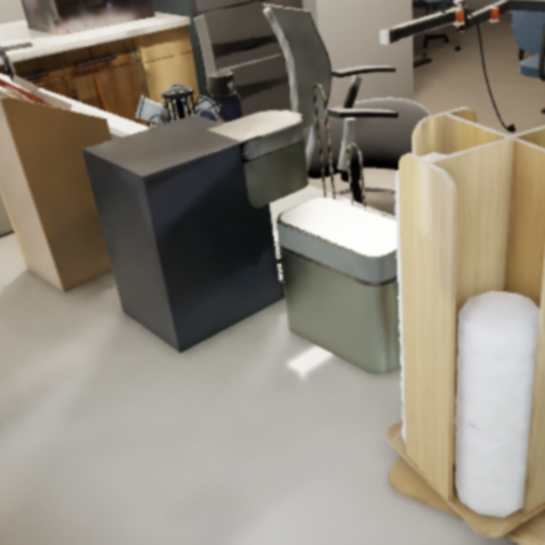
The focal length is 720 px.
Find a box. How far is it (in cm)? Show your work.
Pixel: (50, 198)
Edges: (26, 80), (96, 278)
Apparent size = sqrt((96 - 26)^2 + (278 - 80)^2) = 210 px
Real size ≈ 40.8 cm
Distance from the camera = focal length * real size / apparent size = 720 * 40.8 / 210 = 139.9 cm
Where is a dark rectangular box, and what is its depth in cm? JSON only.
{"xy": [194, 192], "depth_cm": 115.0}
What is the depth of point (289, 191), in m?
1.29
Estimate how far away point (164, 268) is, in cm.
115.6
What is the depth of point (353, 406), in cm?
108.9
